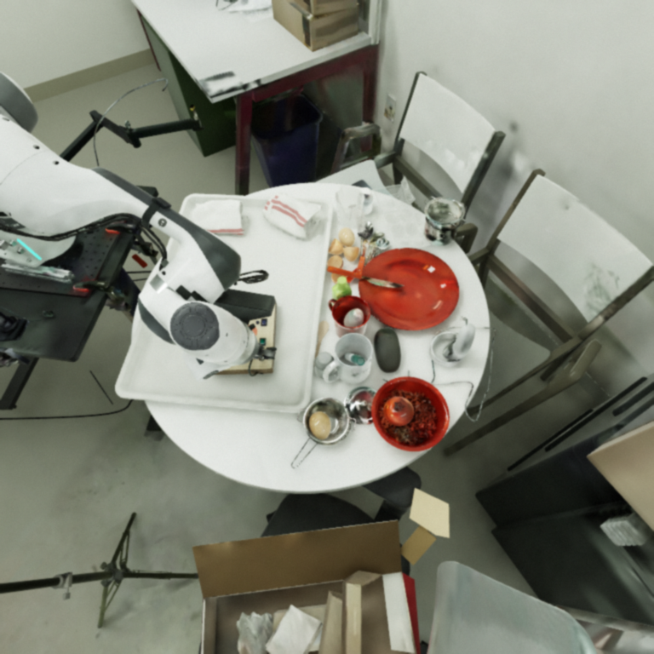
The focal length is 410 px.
(1) Based on this photo, what's the distance between the red plate at pixel column 425, row 303 and the silver cylindrical container at pixel column 439, row 215?
a) 0.274 m b) 0.151 m c) 0.083 m
Solution: a
(2) Next, the distance between the white printed mug at pixel column 366, row 352 and the chair at pixel column 455, row 149.
a) 0.578 m b) 0.994 m c) 0.336 m
Solution: b
(3) Which has the lower depth value, the red plate at pixel column 425, row 303 or point column 573, row 236?
a) the red plate at pixel column 425, row 303 b) point column 573, row 236
Solution: a
